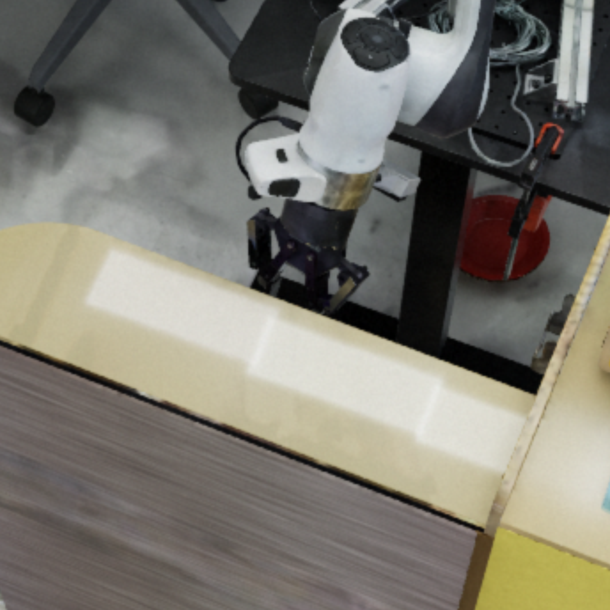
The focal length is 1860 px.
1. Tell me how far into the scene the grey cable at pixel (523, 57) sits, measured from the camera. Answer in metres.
Around 2.40 metres.
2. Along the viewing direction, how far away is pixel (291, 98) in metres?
Roughly 2.40 metres.
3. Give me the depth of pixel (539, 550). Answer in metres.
Roughly 1.78 metres.
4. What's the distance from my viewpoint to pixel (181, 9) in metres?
I'd estimate 3.37 metres.
